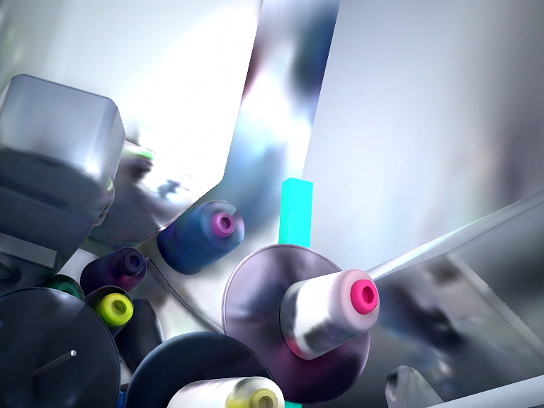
From this vantage point, how far off is the blue thread cone at [201, 234], in meters? Use a full sentence.
The estimated depth of the blue thread cone at [201, 234] from the camera is 1.5 m.

what depth is the cord at [188, 307] at
Use meters. Use a full sentence.
The z-distance from the camera to the cord at [188, 307] is 1.5 m.

What is the distance between the camera and the spot at [465, 404], in meters? Use a full sentence.
In this image, the depth of the spot at [465, 404] is roughly 1.0 m.

The spot at [465, 404] to the spot at [37, 314], how far, in meters? Use a full sentence.
A straight line from the spot at [465, 404] to the spot at [37, 314] would be 0.4 m long.

Camera-to-spot at [166, 15] range, in meters? Use a full sentence.
Looking through the camera, the spot at [166, 15] is about 1.3 m away.

